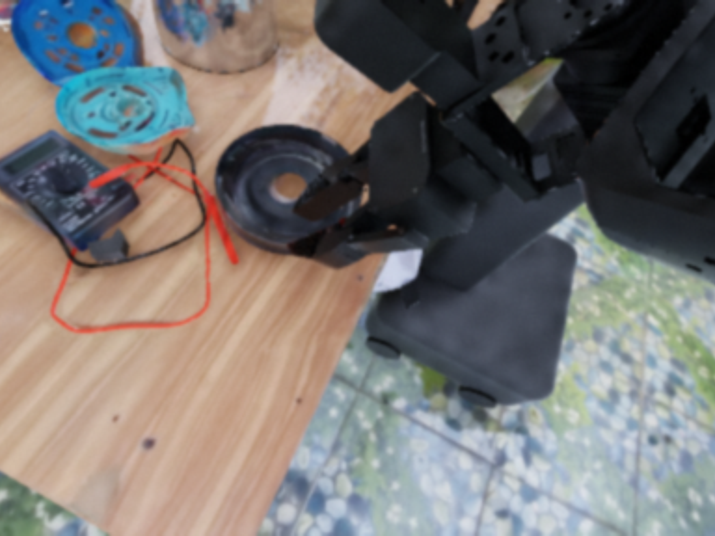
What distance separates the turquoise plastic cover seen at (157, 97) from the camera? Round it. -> about 41cm
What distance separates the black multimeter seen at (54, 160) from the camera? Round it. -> about 34cm
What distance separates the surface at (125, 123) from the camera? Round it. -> about 38cm
